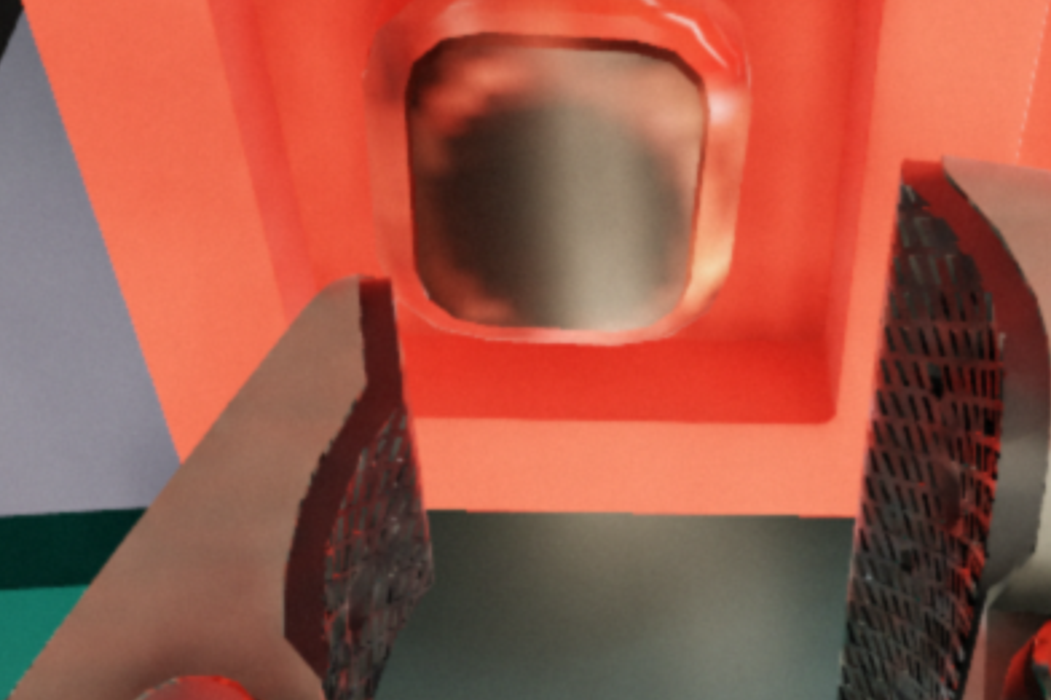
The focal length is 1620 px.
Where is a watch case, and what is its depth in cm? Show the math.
Pixel: (580, 194)
Edges: (367, 147), (744, 157)
Size in the image = sqrt((744 - 367)^2 + (157 - 147)^2) = 377 px
Real size ≈ 3.2 cm
Distance from the camera = focal length * real size / size in the image = 1620 * 3.2 / 377 = 13.8 cm
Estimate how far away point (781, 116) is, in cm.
14.7
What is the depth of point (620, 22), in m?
0.13
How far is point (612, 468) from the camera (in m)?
0.17
